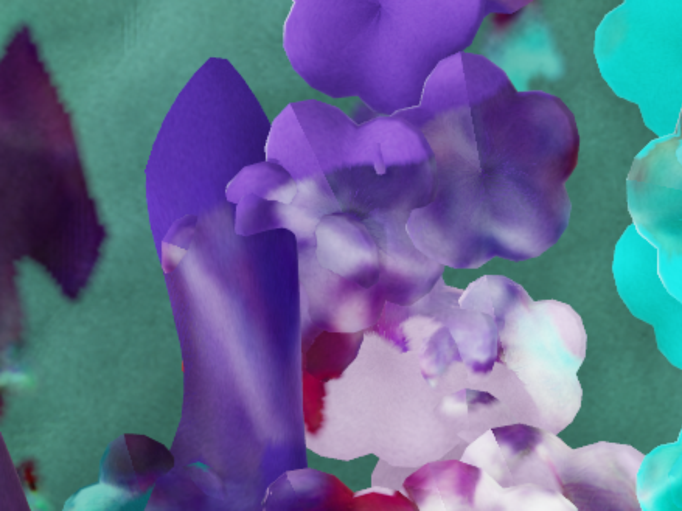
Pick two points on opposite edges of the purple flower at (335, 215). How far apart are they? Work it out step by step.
Real size: about 3.0 cm
Edge pixels: (236, 221), (411, 211)
Apparent size = sqrt((411 - 236)^2 + (221 - 211)^2) = 175 px
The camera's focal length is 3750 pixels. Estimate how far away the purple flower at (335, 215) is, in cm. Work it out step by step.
Distance from the camera = focal length * real size / apparent size = 3750 * 3.0 / 175 = 64.3 cm
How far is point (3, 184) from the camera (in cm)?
67.6
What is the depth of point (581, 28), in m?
0.678
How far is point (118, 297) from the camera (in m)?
0.681
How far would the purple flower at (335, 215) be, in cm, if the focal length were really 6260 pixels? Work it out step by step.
Distance from the camera = focal length * real size / apparent size = 6260 * 3.0 / 175 = 107.3 cm
